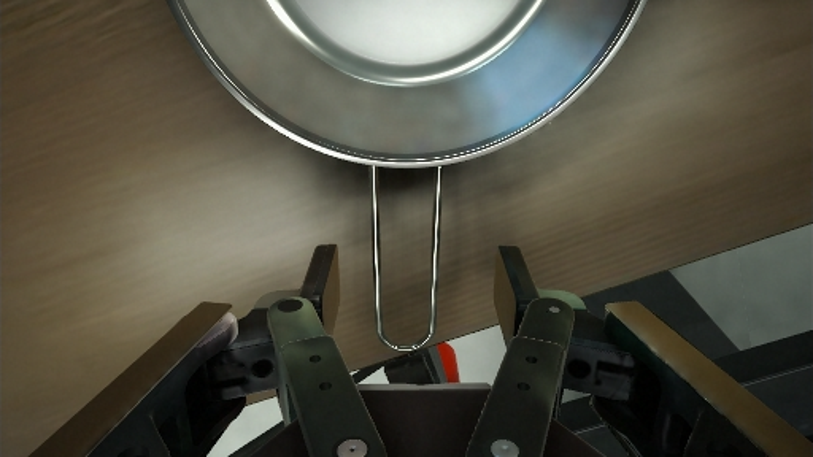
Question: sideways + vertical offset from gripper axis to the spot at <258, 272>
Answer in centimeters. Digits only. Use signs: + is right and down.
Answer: -5.9, 1.0

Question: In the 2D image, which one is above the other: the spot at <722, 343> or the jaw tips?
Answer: the jaw tips

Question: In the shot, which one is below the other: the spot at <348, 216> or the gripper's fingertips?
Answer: the gripper's fingertips

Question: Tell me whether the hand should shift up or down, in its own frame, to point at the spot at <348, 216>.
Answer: up

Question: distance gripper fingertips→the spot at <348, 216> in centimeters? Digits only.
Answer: 3.2

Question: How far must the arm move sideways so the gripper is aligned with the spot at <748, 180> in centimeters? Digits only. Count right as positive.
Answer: 11.6

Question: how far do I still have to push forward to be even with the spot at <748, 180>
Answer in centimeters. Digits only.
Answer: 1.5

